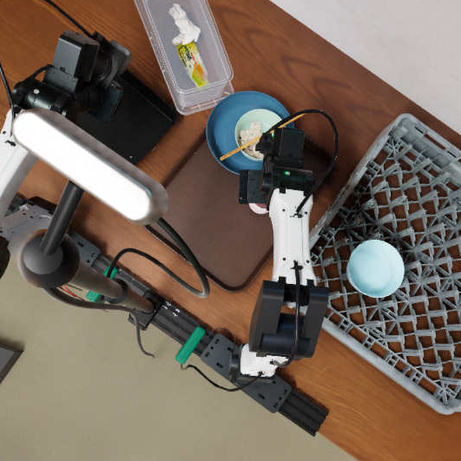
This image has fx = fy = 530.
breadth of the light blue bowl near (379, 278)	0.12 m
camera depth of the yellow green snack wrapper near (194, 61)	1.25 m
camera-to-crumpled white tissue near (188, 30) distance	1.22 m
